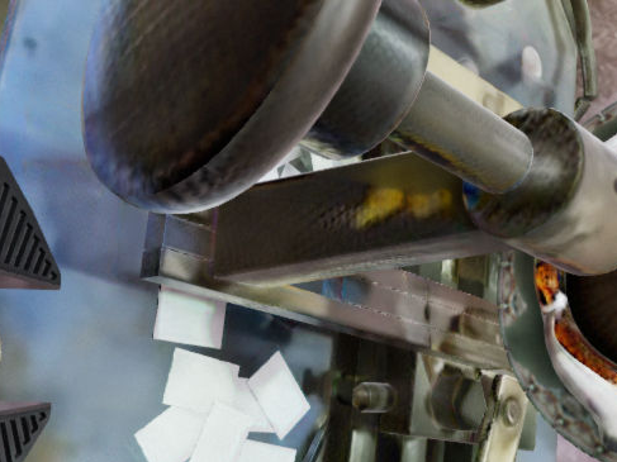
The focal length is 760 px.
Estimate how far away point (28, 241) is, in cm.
18.0
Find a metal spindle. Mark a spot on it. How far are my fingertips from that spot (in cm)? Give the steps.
Where the fingertips would meet: pixel (4, 344), depth ≈ 19.7 cm
Metal spindle: pixel (251, 96), depth ≈ 7.1 cm
Ahead = object depth - fingertip depth = 7.1 - 19.7 = -12.6 cm
Right of the fingertips ≈ 7.9 cm
Down from the fingertips ≈ -3.8 cm
Total distance = √(ahead² + right² + down²) = √((-12.6)² + 7.9² + (-3.8)²) = 15.3 cm
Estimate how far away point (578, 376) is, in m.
0.177
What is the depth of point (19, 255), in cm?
17.7
